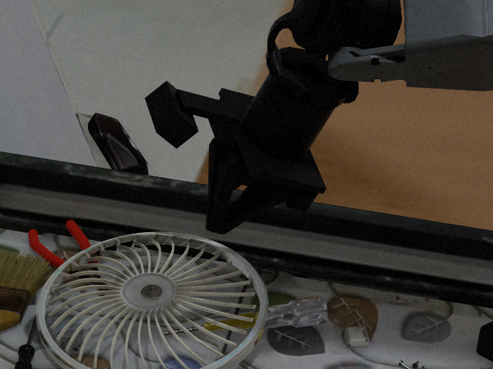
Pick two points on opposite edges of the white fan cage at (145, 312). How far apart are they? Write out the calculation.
Physical span ~ 19.1 cm
Edge pixels: (35, 312), (267, 312)
Span in the image = 267 - 35 = 232 px
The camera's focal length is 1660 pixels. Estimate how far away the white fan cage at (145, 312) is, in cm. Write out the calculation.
Depth = focal length * physical span / span in the image = 1660 * 19.1 / 232 = 136.7 cm
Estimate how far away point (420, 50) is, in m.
1.179
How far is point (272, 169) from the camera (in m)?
1.247
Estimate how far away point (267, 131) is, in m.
1.252
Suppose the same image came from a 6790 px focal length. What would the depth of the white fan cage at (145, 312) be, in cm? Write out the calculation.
Depth = focal length * physical span / span in the image = 6790 * 19.1 / 232 = 559.0 cm
